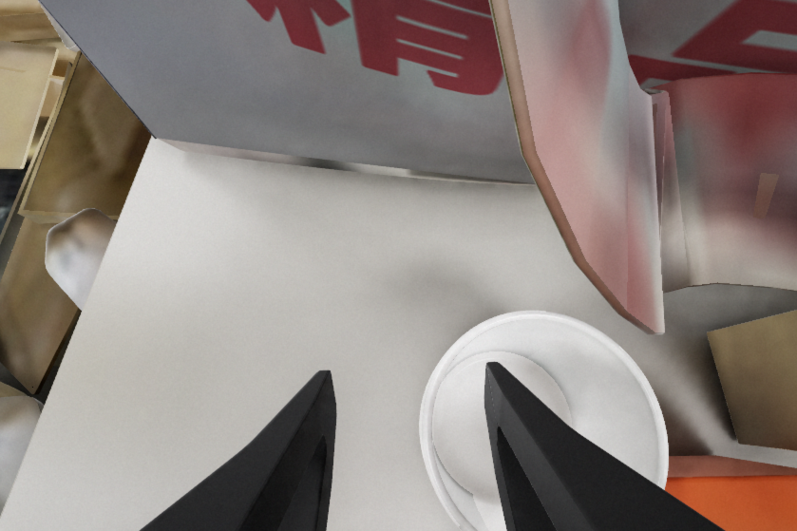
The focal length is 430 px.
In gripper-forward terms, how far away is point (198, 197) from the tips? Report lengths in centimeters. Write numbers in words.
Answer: eleven centimetres
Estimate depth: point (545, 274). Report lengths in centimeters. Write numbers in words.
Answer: eighteen centimetres
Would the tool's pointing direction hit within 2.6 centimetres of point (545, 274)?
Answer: no
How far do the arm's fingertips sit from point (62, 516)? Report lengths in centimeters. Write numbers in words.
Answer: fourteen centimetres
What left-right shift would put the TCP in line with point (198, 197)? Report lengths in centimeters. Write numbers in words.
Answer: nine centimetres left
